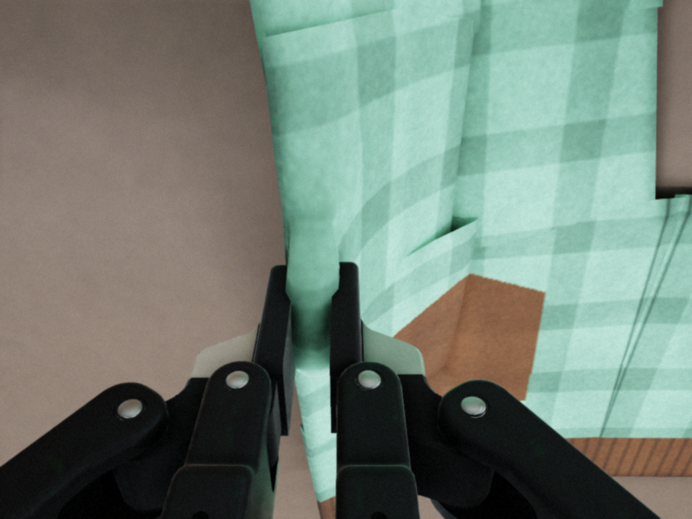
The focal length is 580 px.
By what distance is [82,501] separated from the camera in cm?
10.6

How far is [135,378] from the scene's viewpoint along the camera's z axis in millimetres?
275

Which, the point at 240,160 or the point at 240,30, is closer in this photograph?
the point at 240,30

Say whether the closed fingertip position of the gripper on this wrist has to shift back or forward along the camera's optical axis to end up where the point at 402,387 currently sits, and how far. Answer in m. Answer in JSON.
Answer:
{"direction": "back", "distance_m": 0.038}

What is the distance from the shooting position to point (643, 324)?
0.245 meters

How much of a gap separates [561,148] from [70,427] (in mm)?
168

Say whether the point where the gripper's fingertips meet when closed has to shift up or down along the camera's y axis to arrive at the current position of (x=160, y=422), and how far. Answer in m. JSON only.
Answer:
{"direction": "down", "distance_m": 0.020}

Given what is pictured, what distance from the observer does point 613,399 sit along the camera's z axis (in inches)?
10.69

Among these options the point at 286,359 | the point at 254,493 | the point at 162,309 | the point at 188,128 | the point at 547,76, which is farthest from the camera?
the point at 162,309

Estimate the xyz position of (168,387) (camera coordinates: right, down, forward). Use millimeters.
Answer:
(-85, 61, 278)

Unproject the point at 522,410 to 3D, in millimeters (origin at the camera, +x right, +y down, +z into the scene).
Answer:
(31, 26, 101)

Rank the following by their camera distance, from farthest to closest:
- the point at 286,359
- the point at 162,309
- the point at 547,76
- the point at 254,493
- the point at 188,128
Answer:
1. the point at 162,309
2. the point at 188,128
3. the point at 547,76
4. the point at 286,359
5. the point at 254,493

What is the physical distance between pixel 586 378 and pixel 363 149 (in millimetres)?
175

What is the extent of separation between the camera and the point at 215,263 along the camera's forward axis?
0.777 feet

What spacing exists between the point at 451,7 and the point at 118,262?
16.0cm

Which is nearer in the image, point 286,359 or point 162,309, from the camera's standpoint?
point 286,359

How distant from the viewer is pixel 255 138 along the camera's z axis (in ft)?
0.677

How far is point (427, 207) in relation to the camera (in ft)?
0.634

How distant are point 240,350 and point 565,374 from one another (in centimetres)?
18.8

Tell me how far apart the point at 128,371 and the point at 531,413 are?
21.9cm

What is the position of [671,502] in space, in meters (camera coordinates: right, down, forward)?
(0.182, 0.136, 0.325)

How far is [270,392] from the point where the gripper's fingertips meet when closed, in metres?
0.047

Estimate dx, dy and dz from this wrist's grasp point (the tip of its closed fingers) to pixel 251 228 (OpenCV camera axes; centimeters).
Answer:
(-2.9, -2.1, 7.6)

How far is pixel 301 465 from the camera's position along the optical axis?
0.310 m

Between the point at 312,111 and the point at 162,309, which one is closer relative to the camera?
the point at 312,111

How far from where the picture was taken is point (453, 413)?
10.0cm

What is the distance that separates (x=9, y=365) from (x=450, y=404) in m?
0.245
